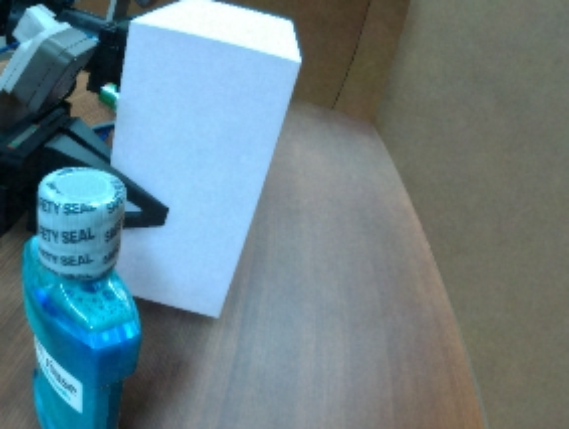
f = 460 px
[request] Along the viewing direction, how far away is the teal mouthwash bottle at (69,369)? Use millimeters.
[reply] 156 millimetres
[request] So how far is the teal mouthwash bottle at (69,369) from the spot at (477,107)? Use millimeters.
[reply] 547 millimetres
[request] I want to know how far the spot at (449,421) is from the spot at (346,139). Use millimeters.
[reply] 631 millimetres
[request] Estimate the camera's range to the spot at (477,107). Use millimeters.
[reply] 543 millimetres
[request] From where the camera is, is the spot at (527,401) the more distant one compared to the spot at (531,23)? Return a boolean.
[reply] false
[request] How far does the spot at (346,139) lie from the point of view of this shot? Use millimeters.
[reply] 885 millimetres
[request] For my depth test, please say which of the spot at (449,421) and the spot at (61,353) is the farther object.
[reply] the spot at (449,421)
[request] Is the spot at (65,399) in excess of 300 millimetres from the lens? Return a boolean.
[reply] false
